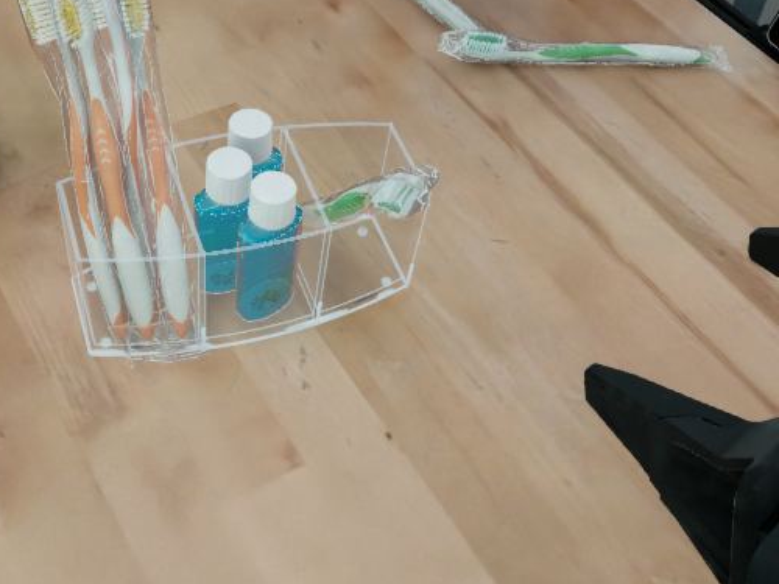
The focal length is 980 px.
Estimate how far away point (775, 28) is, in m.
0.693
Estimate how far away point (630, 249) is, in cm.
58.4
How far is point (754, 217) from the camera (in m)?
0.607
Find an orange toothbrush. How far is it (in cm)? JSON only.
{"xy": [78, 161], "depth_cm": 47.0}
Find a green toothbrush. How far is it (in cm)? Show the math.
Location: (494, 44)
Opposite edges: (439, 43), (703, 62)
Apparent size = √((703 - 439)² + (62 - 43)²) = 265 px
Real size ≈ 18.9 cm
Depth = focal length · real size / apparent size = 980 · 18.9 / 265 = 69.9 cm
